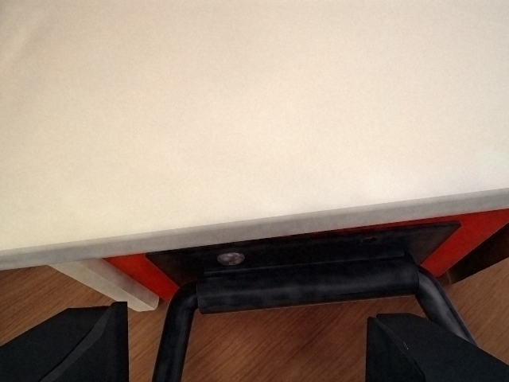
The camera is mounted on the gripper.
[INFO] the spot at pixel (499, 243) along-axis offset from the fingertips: 0.034 m.
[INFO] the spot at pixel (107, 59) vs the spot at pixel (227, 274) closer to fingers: The spot at pixel (227, 274).
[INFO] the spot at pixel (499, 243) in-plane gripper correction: Right: 0.077 m, then up: 0.014 m.
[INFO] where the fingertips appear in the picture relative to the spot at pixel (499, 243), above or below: Below.
